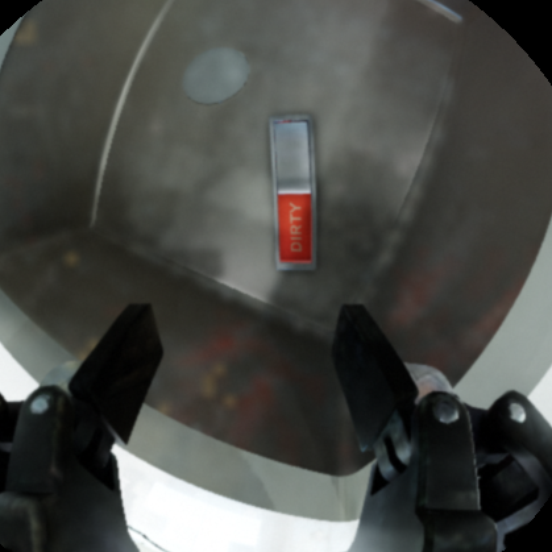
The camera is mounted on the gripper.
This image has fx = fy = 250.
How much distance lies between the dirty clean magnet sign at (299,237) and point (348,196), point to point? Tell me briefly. It comes to 7.4 cm.
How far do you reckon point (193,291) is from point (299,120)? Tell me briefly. About 23.6 cm apart.
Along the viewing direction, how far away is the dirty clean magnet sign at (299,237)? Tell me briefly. Somewhere near 28.2 cm.
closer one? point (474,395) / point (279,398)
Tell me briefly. That would be point (474,395).
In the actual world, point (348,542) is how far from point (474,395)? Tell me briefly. About 18.3 cm apart.
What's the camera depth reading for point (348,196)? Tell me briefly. That's 26.2 cm.
